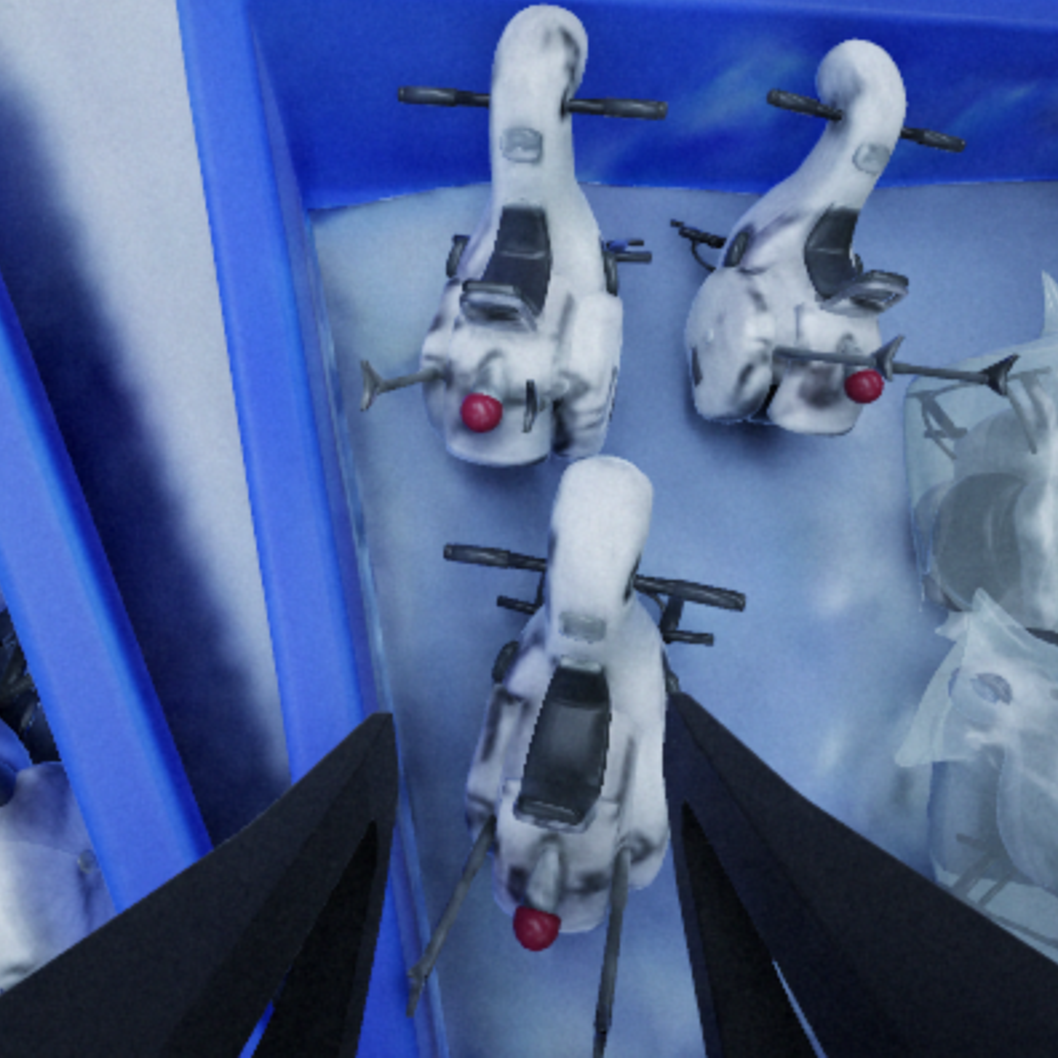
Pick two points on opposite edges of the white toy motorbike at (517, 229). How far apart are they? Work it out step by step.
Actual span ~ 12.5 cm
Edge pixels: (485, 464), (548, 5)
Apparent span = sqrt((548 - 485)**2 + (464 - 5)**2) = 463 px
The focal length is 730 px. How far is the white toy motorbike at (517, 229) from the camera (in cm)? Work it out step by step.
Distance = focal length * actual span / apparent span = 730 * 12.5 / 463 = 19.7 cm
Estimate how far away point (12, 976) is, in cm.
15.4
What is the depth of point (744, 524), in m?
0.292
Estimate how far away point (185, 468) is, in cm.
24.2
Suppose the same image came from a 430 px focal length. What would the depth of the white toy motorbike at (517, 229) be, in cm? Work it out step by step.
Distance = focal length * actual span / apparent span = 430 * 12.5 / 463 = 11.6 cm
